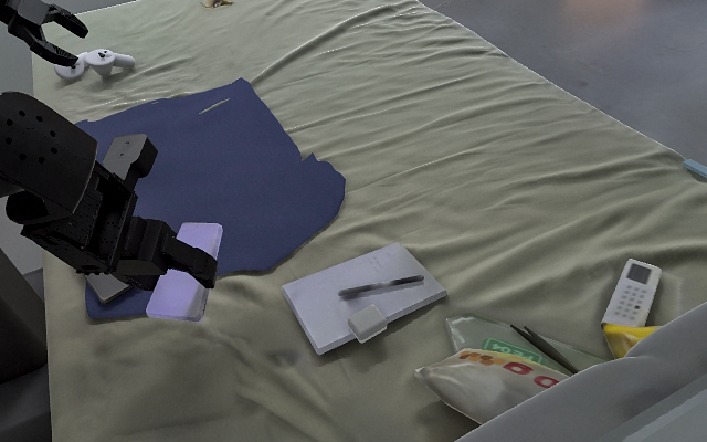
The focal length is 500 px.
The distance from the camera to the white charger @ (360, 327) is 71.6 centimetres.
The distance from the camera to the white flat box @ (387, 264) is 82.8 centimetres.
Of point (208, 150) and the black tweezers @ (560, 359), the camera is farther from point (208, 150).
